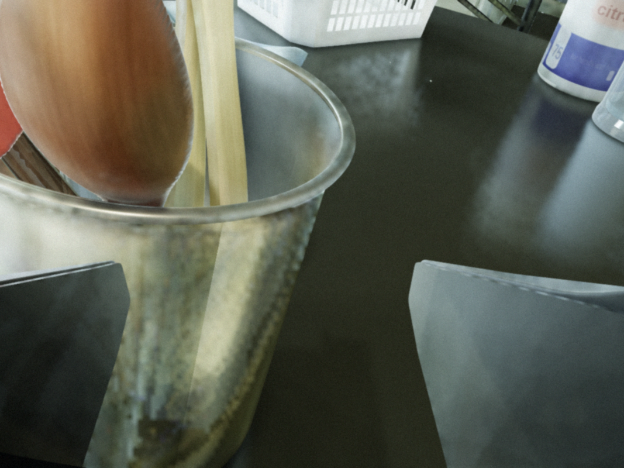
### Which is nearer to the camera, would you say: the spot at pixel [580, 271] or the spot at pixel [276, 224]?
the spot at pixel [276, 224]

### nearer the camera? the spot at pixel [121, 296] or the spot at pixel [437, 238]
the spot at pixel [121, 296]

### Find the depth of the spot at pixel [23, 336].
3.2 inches

